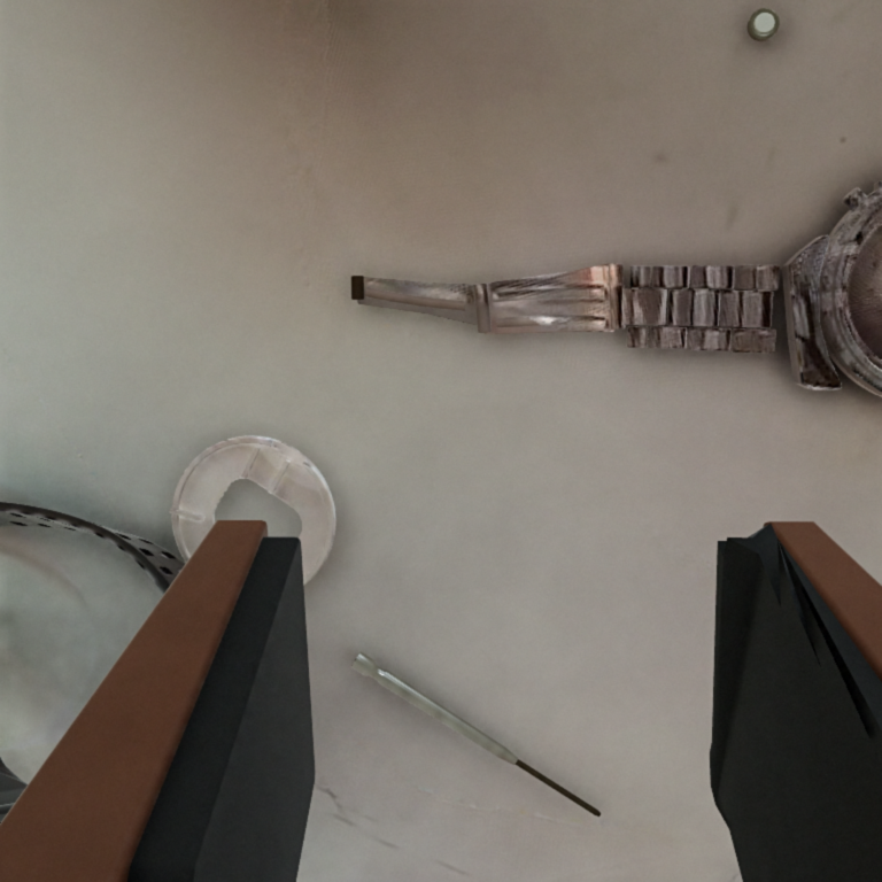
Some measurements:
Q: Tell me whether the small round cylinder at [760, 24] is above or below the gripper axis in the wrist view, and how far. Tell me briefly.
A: 6.1 centimeters up in the wrist view.
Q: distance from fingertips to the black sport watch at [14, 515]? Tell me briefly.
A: 17.4 centimeters.
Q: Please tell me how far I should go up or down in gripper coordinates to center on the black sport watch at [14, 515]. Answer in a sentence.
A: It's 4.7 centimeters down in the gripper's frame.
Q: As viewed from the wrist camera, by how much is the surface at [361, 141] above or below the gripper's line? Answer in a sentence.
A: Moving 3.7 centimeters up aligns it.
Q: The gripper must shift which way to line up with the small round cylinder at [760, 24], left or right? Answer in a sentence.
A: Pretty sure it's right.
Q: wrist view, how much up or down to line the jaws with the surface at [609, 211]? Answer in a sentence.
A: Nudge it 2.2 centimeters up.
